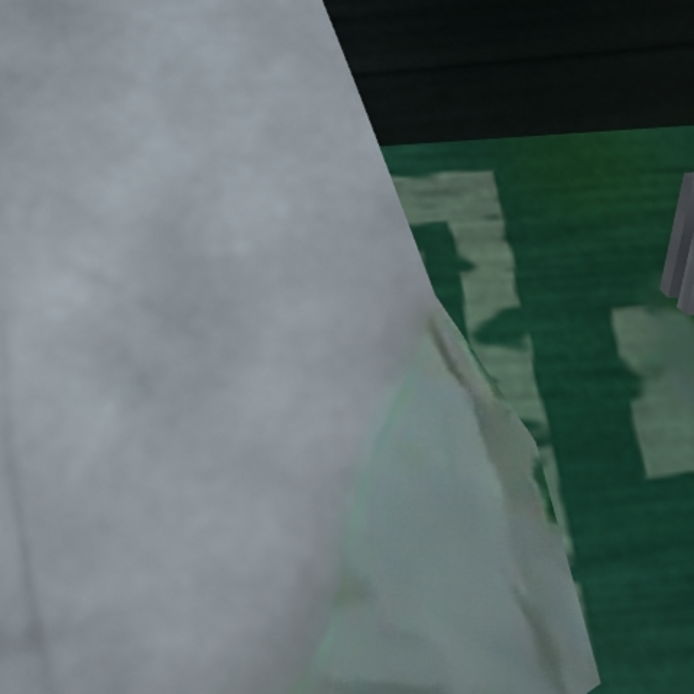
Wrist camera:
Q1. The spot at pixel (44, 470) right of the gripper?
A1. No

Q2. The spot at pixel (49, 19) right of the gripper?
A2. No

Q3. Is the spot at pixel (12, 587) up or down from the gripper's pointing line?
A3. down

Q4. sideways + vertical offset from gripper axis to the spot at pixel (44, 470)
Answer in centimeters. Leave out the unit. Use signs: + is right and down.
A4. (-5.3, 16.0)

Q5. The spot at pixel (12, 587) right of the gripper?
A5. No

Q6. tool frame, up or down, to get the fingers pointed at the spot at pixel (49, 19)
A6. down

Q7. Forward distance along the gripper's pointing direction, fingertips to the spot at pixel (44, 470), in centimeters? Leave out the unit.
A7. 19.3

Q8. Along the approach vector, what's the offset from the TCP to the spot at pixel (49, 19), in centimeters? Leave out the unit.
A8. 33.5

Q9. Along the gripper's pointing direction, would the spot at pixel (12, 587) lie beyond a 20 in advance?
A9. No

